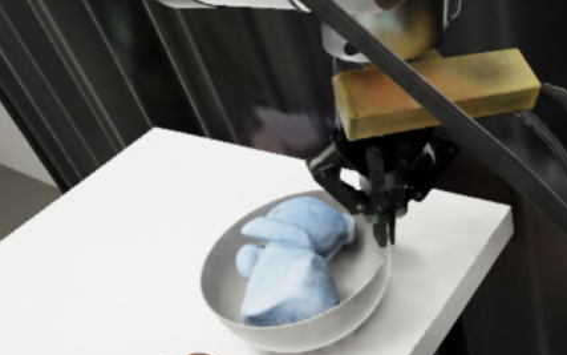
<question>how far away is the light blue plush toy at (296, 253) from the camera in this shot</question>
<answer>Approximately 518 mm.</answer>
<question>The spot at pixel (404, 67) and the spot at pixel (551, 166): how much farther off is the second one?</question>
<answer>Approximately 618 mm.</answer>
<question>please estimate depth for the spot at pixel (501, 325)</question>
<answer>Approximately 1094 mm.</answer>
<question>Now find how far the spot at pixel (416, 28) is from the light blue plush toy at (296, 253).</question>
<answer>Approximately 203 mm.</answer>
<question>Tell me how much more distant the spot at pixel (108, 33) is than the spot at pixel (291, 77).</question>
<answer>Approximately 293 mm.</answer>
